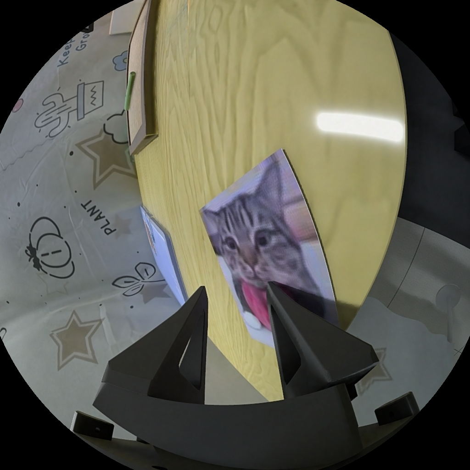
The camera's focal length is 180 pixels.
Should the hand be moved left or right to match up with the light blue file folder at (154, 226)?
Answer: The light blue file folder? left.
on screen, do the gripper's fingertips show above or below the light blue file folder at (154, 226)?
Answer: In the shot, the gripper's fingertips are below the light blue file folder at (154, 226).
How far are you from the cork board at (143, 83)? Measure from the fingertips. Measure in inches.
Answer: About 11.1 inches from the cork board.
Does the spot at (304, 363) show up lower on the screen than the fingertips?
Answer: Yes.
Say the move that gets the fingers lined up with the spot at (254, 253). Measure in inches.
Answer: Shift it 0.5 inches to the right and 0.8 inches up.
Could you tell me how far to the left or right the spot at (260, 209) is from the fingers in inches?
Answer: About 0.5 inches to the right, I think.
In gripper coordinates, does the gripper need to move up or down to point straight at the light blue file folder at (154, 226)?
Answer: In gripper coordinates, the vertical direction toward the light blue file folder at (154, 226) is down.
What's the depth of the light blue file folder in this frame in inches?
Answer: Maybe 14.0 inches.
